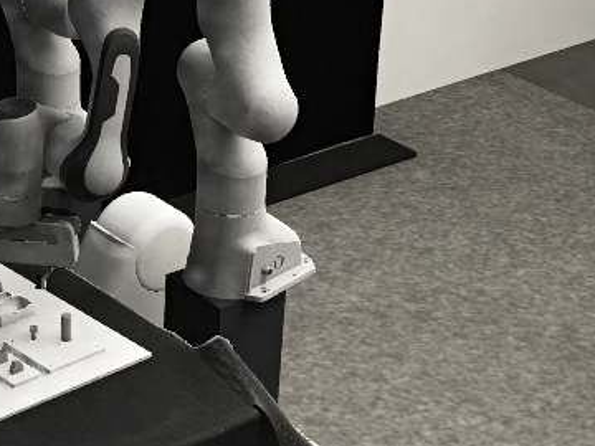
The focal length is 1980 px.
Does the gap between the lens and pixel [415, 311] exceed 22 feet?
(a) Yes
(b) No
b
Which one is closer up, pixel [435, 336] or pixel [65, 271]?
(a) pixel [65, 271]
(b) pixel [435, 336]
a
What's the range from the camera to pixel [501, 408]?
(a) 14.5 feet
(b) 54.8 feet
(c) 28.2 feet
a
